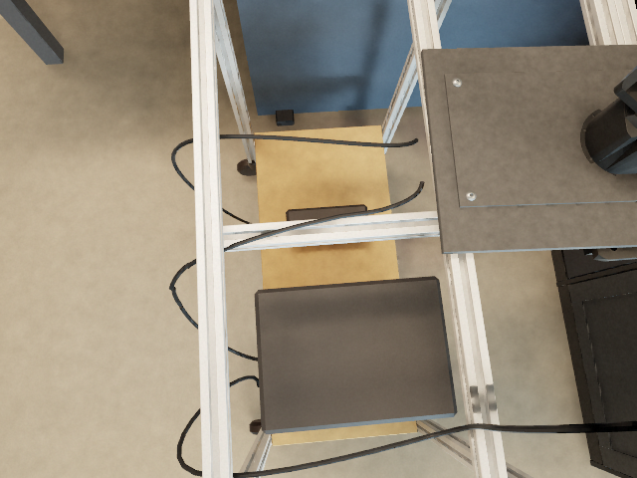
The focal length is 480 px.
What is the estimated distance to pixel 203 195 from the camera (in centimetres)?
41.0

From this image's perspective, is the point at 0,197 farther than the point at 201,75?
Yes

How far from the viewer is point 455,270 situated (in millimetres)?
397

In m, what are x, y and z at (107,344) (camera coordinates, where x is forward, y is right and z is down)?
(0.954, -0.420, 0.209)

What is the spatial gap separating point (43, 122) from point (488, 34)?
3.066 feet

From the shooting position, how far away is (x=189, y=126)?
3.482 ft

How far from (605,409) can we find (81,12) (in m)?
1.387

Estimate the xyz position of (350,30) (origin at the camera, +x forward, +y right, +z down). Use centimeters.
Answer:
(81.1, 5.5, -35.4)

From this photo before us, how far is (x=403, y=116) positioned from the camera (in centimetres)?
108.5

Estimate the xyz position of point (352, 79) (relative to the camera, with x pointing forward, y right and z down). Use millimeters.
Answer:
(955, 69, -319)

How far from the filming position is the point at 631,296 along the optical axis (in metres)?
0.785

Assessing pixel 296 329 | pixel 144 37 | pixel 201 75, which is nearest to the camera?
pixel 201 75

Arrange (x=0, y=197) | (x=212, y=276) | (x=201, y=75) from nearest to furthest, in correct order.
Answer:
(x=212, y=276) < (x=201, y=75) < (x=0, y=197)

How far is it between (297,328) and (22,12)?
85.5cm

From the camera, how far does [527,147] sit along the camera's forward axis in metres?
0.413

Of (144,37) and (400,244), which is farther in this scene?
(144,37)

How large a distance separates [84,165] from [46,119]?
5.55 inches

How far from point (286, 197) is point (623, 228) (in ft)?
1.818

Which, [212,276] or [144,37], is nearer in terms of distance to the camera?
[212,276]

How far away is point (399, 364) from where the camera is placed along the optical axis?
1.780 ft

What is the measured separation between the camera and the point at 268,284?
819 mm

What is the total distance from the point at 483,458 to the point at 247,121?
0.610 m

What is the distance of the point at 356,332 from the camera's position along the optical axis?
549 millimetres
